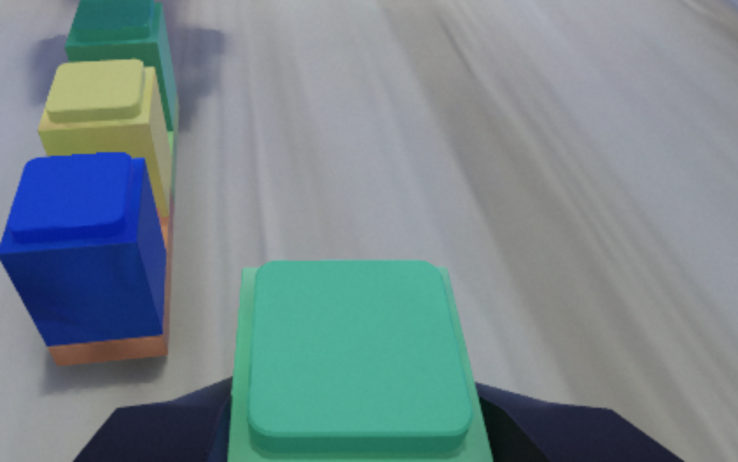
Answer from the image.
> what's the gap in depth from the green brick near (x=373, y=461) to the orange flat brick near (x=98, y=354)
3.5 inches
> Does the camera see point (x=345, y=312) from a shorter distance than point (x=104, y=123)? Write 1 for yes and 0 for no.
1
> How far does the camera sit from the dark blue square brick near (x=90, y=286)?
5.4 inches
